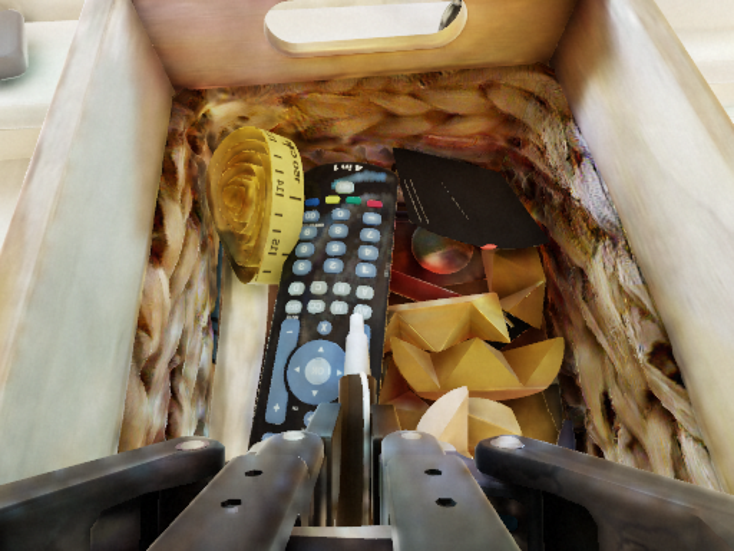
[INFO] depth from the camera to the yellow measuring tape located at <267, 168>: 188mm
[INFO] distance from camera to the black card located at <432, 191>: 213mm
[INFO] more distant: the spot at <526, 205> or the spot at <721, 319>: the spot at <526, 205>
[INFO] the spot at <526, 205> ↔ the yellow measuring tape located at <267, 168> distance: 131mm
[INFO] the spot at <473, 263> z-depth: 226mm
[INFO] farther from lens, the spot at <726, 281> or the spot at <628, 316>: the spot at <628, 316>
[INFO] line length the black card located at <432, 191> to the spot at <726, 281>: 124mm
